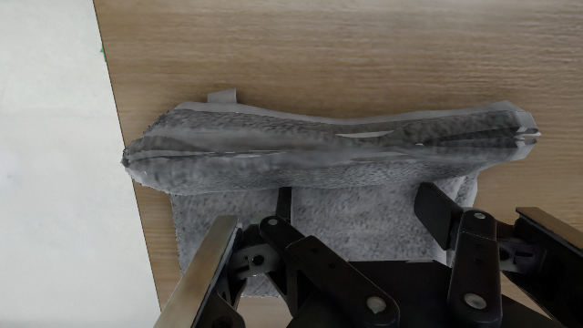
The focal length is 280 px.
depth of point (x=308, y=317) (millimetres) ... 78
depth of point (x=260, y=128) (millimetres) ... 123
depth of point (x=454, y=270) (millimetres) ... 83
